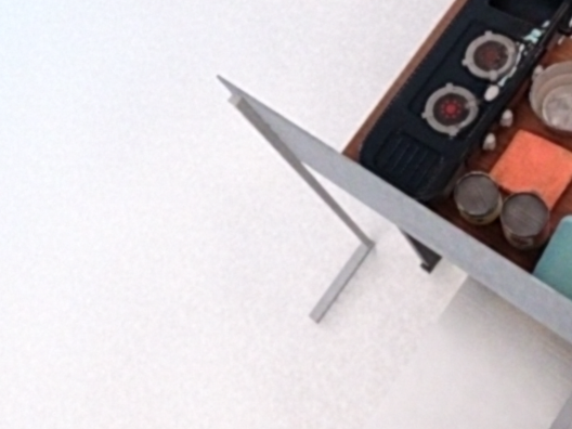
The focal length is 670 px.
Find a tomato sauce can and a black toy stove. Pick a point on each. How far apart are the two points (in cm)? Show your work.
Tomato sauce can: at (528, 213), depth ≈ 93.5 cm
Black toy stove: at (425, 151), depth ≈ 105.7 cm
Gap in the image plane ≈ 14.7 cm
Depth gap = 105.7 − 93.5 = 12.2 cm
Total distance = √(gap in the image plane² + depth gap²) = √(14.7² + 12.2²) = 19.1 cm
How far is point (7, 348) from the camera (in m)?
2.043
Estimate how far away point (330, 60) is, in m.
2.097
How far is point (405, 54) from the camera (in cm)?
202.0
